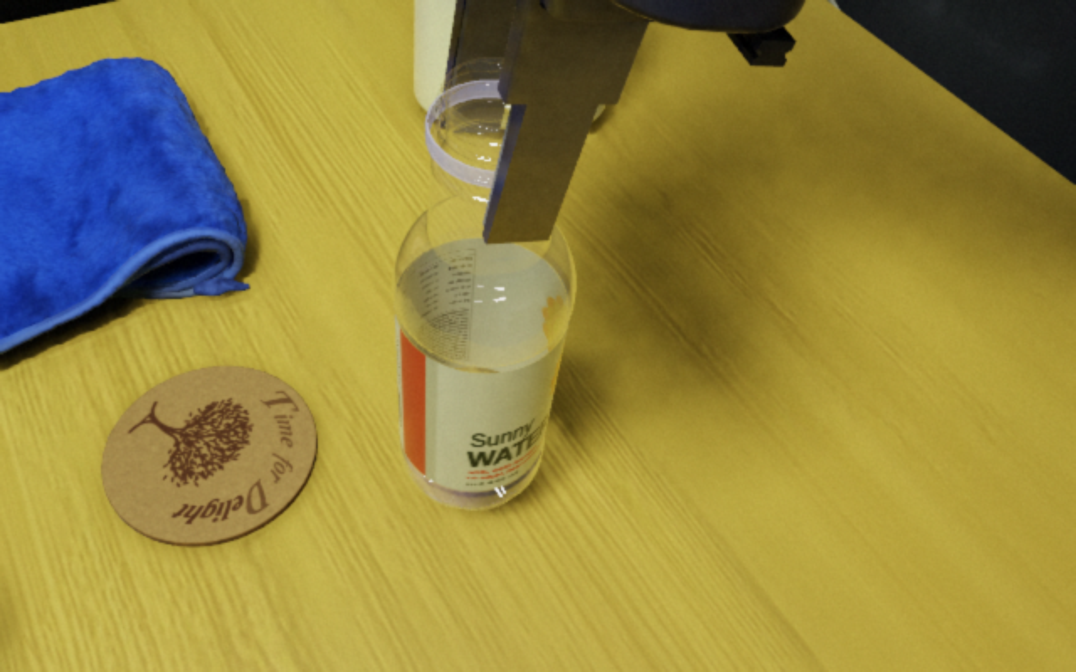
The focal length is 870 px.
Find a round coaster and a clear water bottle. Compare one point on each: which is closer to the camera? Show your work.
Round coaster: pixel (229, 471), depth ≈ 39.5 cm
Clear water bottle: pixel (453, 291), depth ≈ 26.7 cm
Comparison: 26.7 < 39.5
Closer to the camera: clear water bottle
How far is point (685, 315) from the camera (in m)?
0.488
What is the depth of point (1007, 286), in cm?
52.8
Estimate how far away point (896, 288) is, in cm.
51.7
